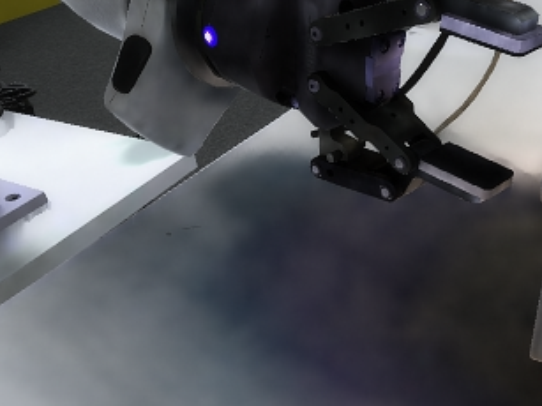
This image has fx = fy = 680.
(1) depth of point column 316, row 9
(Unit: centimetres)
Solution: 32.6cm from the camera.
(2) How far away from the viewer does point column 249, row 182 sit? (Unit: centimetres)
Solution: The depth is 46.6cm.
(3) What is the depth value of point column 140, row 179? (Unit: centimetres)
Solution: Somewhere near 81.3cm.
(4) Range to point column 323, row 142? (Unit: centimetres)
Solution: Roughly 36.5cm from the viewpoint.
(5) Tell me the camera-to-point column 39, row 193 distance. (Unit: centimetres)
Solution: Maybe 77.1cm.
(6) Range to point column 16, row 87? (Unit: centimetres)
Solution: 106.7cm from the camera.
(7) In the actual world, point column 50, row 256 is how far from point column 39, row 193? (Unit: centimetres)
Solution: About 10.6cm.
